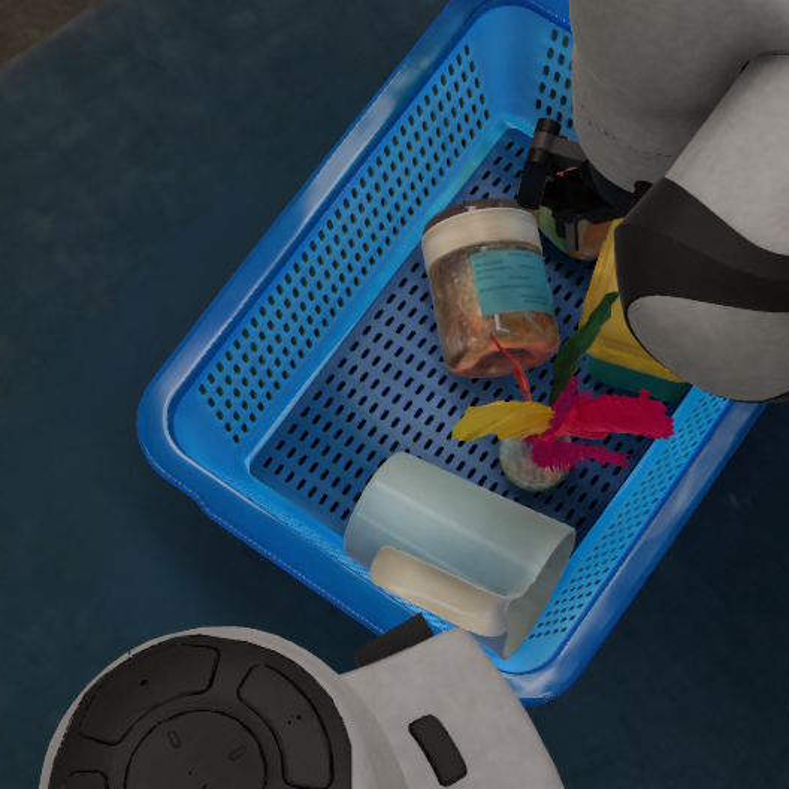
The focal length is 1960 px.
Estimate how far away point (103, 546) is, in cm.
110.6
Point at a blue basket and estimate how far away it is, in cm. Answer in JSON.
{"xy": [245, 499], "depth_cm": 100.2}
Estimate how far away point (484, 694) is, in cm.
58.9
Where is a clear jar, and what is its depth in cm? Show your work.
Pixel: (514, 292)
Edge pixels: (436, 321), (551, 298)
Size in the image = √((551 − 436)² + (321 − 298)²) = 117 px
Real size ≈ 6.5 cm
Distance from the camera = focal length × real size / size in the image = 1960 × 6.5 / 117 = 108.9 cm
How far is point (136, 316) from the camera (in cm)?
115.1
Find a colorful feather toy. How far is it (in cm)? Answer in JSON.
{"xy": [531, 458], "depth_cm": 107.3}
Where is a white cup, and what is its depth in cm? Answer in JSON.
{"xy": [505, 564], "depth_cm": 101.4}
